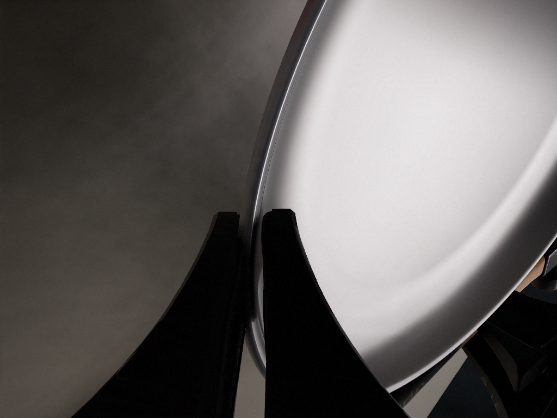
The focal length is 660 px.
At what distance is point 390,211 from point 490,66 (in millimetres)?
51

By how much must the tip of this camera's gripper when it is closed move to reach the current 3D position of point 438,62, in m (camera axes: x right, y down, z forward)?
(0.047, -0.048, 0.025)

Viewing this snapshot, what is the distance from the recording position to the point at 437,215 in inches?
8.57

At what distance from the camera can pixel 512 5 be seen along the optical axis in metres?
0.183

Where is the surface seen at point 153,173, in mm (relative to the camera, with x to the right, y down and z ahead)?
(-49, -14, 260)

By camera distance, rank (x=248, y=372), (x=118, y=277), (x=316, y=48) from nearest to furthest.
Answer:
(x=316, y=48)
(x=118, y=277)
(x=248, y=372)

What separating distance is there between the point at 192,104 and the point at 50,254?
0.078 m

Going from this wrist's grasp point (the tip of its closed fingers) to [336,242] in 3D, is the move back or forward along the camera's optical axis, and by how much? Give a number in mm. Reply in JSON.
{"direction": "forward", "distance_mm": 35}

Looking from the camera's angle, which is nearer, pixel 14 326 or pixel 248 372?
pixel 14 326

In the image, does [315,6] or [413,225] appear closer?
[315,6]

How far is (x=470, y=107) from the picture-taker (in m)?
0.196

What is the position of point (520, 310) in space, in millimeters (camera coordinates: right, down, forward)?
(134, 56, 363)

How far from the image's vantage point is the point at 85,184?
0.792ft

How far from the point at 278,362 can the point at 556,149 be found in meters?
0.198

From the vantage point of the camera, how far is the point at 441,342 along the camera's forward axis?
248mm

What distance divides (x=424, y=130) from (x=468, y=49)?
2.5 centimetres

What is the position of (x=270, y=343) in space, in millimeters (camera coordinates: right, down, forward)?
(-1, 21, 104)

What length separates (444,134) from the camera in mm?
193

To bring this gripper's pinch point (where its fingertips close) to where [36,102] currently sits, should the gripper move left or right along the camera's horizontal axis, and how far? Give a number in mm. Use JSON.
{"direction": "left", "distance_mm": 73}

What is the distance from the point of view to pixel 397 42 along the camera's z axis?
0.155 metres

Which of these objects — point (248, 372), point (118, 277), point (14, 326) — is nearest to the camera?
point (14, 326)

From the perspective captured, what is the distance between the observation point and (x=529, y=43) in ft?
0.661

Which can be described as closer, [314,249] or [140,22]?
[314,249]

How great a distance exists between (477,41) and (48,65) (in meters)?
0.131

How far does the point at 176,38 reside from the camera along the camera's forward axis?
235mm

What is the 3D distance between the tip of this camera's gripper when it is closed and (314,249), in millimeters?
32

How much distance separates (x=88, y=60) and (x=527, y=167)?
0.165 m
